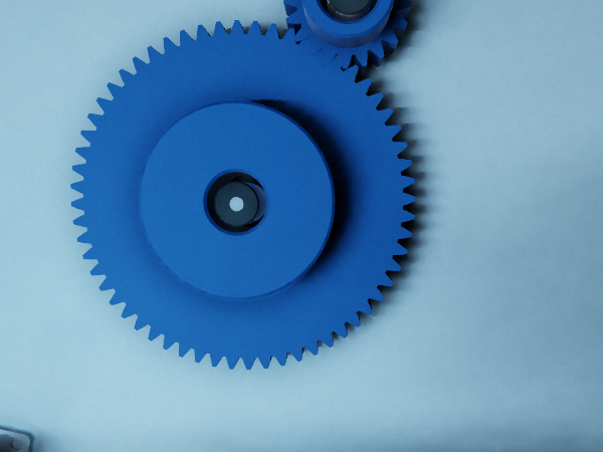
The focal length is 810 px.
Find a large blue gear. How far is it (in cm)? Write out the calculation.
Location: (211, 300)
Endpoints: (102, 114), (392, 285)
Size in pixels = √((392 - 102)² + (285 - 114)²) = 337 px
Physical size ≈ 6.0 cm
Depth = focal length × physical size / size in pixels = 810 × 6.0 / 337 = 14.4 cm
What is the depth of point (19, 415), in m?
0.165
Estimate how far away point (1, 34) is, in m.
0.152
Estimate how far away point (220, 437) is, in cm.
16.5
